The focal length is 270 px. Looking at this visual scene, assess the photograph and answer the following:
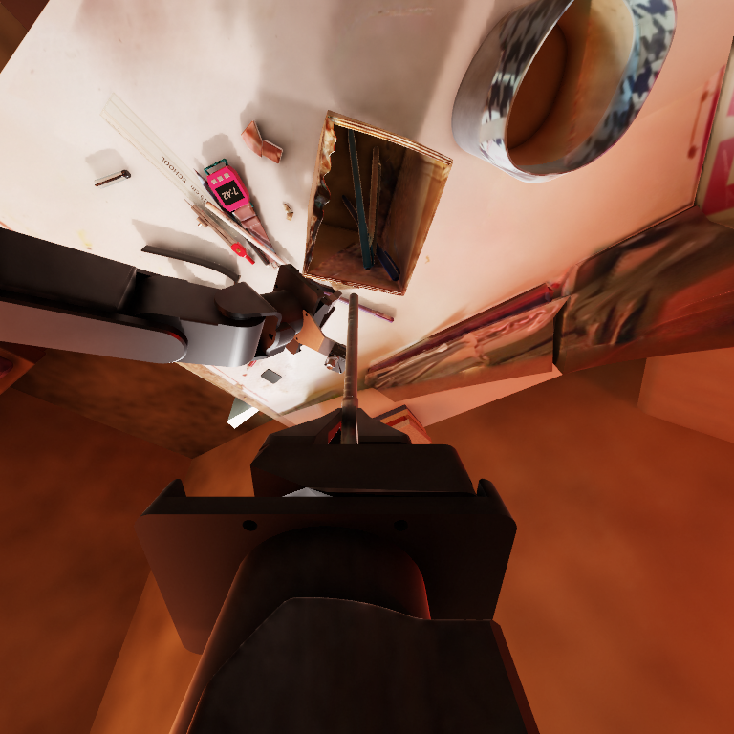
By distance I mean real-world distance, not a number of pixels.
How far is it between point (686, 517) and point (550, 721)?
0.598 meters

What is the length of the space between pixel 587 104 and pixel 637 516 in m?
0.985

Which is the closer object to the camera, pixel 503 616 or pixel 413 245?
pixel 413 245

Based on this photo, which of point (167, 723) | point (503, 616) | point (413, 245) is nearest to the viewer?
point (413, 245)

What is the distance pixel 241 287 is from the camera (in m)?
0.285

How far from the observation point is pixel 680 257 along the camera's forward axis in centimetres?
46.6

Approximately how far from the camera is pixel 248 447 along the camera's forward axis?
1.886 meters

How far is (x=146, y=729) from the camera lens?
1.119 meters

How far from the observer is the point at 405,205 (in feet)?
1.055

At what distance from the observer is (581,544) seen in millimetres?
786

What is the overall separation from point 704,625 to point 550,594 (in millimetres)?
293

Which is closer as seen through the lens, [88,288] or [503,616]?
[88,288]

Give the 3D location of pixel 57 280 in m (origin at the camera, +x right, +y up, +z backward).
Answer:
(-0.225, 0.063, -0.200)

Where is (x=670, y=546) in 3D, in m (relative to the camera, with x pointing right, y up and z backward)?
(0.775, -0.457, -0.701)

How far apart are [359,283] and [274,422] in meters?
1.787

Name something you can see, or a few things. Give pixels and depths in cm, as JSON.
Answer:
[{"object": "clear plastic ruler", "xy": [166, 162], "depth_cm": 33.1}, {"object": "long flat patterned wedge", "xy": [481, 356], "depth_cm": 56.5}, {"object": "houndstooth cylinder", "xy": [552, 76], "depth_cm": 31.0}, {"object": "teal stick", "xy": [367, 259], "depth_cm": 30.9}, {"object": "pink digital watch", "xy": [232, 184], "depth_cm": 34.1}, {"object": "black wristwatch", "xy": [180, 256], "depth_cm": 39.6}]

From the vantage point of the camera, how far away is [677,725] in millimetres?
563

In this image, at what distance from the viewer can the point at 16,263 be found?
19.2 cm
